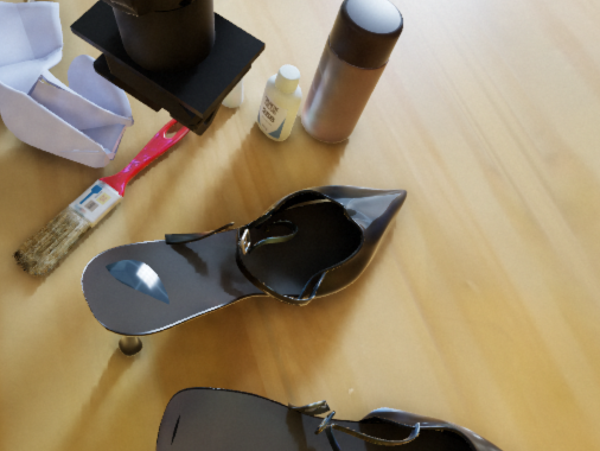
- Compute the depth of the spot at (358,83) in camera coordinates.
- 40.0cm
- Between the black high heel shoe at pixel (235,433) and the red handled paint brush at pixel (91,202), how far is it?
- 20.3cm
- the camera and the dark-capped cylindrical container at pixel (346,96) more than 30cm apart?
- yep
